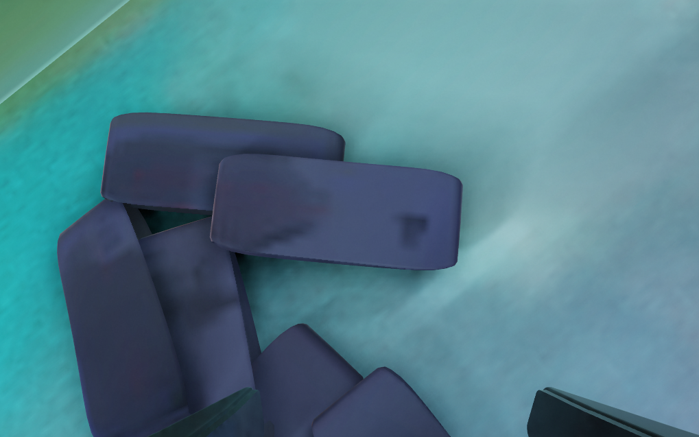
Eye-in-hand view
- pixel (652, 303) depth estimate: 14.8 centimeters
- depth of pixel (468, 330): 15.3 centimeters
- depth at pixel (679, 197): 15.2 centimeters
- pixel (351, 260) range from camera: 14.7 centimeters
